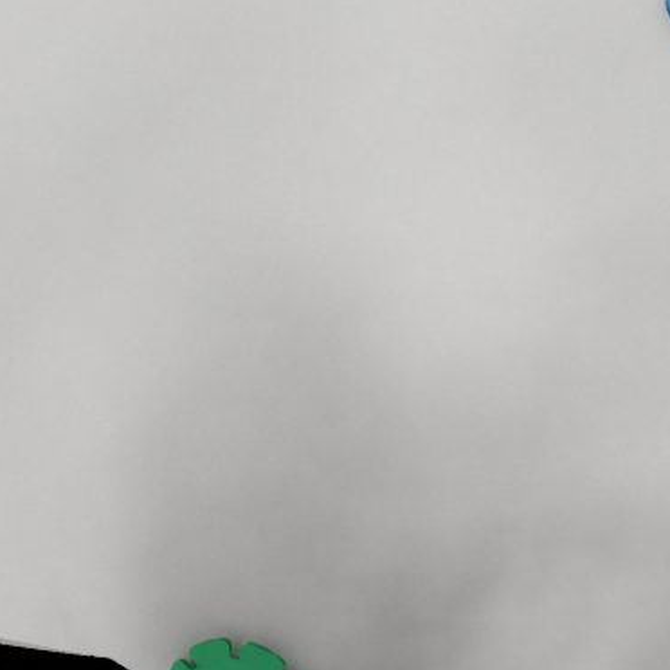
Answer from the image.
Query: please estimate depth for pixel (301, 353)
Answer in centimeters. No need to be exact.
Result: 11cm
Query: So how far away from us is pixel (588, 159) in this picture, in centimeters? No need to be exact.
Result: 10cm
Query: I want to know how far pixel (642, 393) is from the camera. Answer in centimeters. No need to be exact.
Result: 9cm
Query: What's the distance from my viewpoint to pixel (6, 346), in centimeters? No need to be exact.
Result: 12cm
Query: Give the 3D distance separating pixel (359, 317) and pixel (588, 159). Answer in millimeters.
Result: 54mm
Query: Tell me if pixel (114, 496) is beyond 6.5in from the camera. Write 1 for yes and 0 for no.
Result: 0
